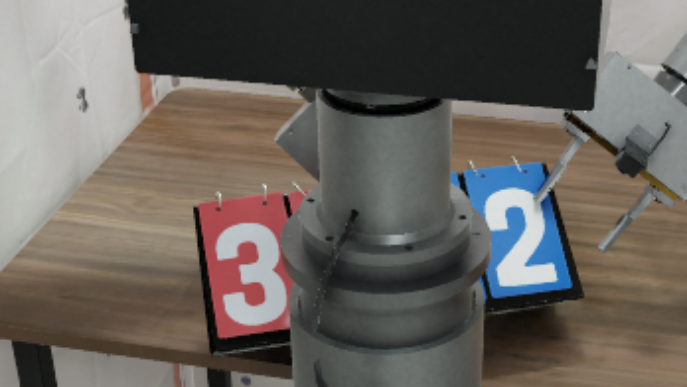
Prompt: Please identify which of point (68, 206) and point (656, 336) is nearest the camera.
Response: It looks like point (656, 336) is nearer.

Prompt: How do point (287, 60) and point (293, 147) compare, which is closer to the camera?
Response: That would be point (287, 60).

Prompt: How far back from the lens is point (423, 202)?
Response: That's 94cm.

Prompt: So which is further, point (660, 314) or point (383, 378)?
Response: The farther one is point (660, 314).

